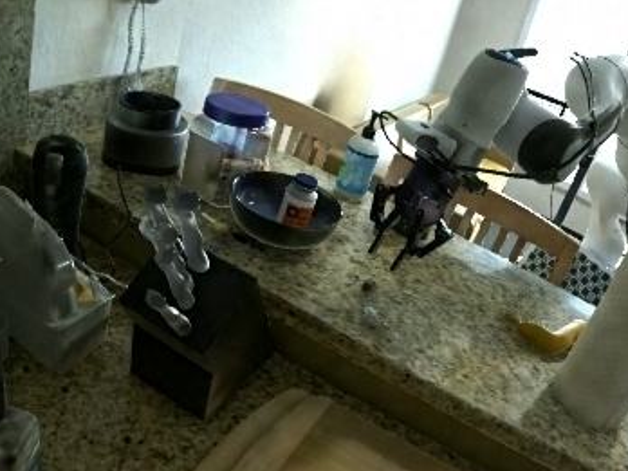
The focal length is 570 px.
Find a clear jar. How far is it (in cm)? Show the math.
Location: (206, 150)
Edge pixels: (216, 206), (232, 126)
Span in pixels = √((232 − 216)² + (206 − 126)²) = 82 px
True span ≈ 14.3 cm
Depth = focal length × true span ÷ span in pixels = 570 × 14.3 ÷ 82 = 99.4 cm
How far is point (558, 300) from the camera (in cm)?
100.9
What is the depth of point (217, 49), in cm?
148.2
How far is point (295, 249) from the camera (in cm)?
93.9
